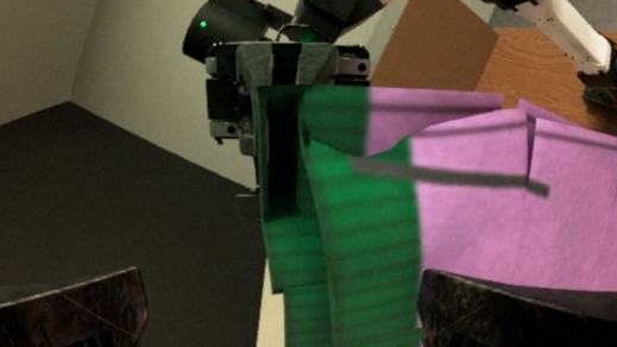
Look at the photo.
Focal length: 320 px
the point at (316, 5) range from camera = 23.4 centimetres
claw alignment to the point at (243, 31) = left: 3.4 centimetres and up: 11.0 centimetres
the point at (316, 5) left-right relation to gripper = right
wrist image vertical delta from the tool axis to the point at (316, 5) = up: 12.9 centimetres
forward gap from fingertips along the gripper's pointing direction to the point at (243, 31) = 18.8 centimetres
